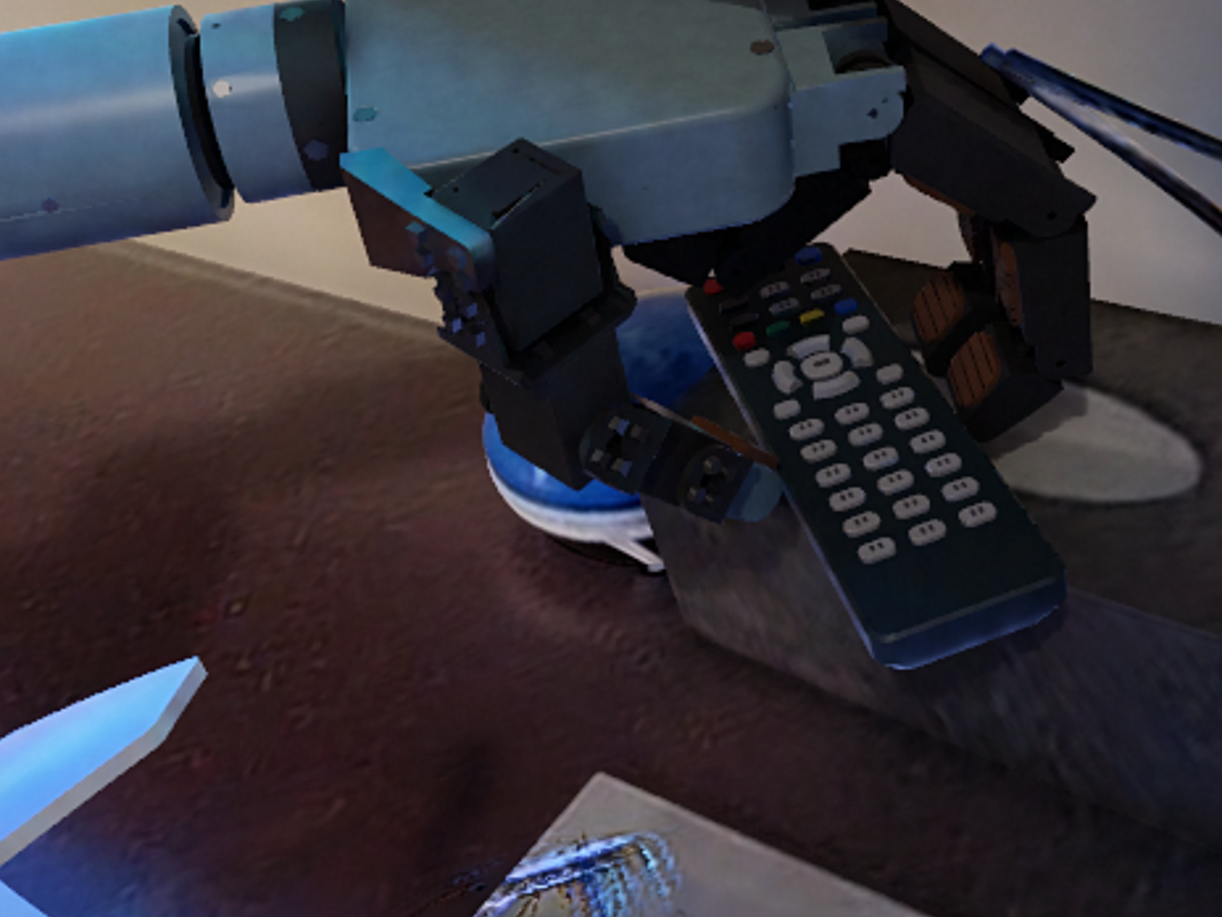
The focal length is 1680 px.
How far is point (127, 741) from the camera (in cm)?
27.0
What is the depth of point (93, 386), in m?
0.724
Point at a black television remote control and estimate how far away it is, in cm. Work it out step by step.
Pixel: (830, 351)
Opposite edges: (786, 495), (950, 407)
Apparent span = √((950 − 786)² + (495 − 407)²) = 186 px
Actual span ≈ 4.7 cm
Distance = focal length × actual span ÷ apparent span = 1680 × 4.7 ÷ 186 = 42.5 cm
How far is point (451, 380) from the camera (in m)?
0.671
